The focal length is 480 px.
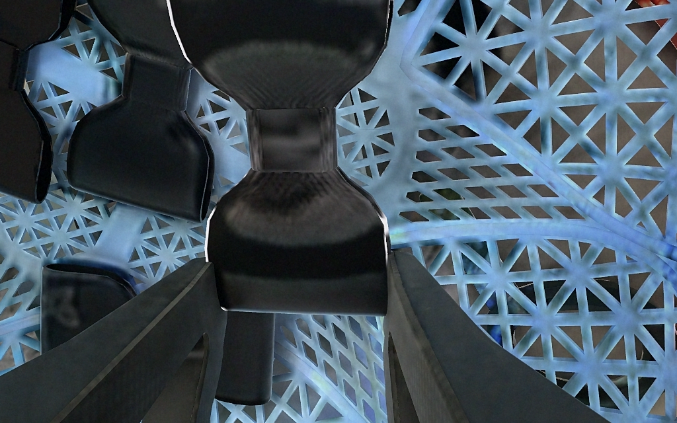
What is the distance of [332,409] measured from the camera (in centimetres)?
15.0

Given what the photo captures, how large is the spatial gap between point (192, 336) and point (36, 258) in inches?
3.67

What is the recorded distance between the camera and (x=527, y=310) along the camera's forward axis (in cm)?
11.0

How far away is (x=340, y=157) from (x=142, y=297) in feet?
0.222

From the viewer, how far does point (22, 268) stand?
0.458ft

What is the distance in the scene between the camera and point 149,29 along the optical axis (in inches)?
4.31

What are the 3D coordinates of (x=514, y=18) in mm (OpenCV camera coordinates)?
(36, -40, 99)

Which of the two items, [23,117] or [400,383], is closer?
[400,383]

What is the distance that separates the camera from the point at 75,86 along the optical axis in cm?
12.2

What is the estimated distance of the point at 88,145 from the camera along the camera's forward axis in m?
0.118

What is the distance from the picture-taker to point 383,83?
117mm

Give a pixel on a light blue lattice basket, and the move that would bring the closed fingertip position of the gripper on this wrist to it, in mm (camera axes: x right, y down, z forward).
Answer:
[405,93], offset (23, -42, 24)

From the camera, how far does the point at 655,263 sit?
0.091 m

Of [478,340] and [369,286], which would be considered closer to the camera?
[478,340]

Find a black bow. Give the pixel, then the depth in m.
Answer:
(289, 49), 0.072 m

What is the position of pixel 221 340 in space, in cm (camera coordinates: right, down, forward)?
(-2.2, 2.4, 9.0)

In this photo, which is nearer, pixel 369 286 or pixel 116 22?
pixel 369 286

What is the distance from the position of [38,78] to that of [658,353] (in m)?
0.153

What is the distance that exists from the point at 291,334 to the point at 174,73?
81 mm
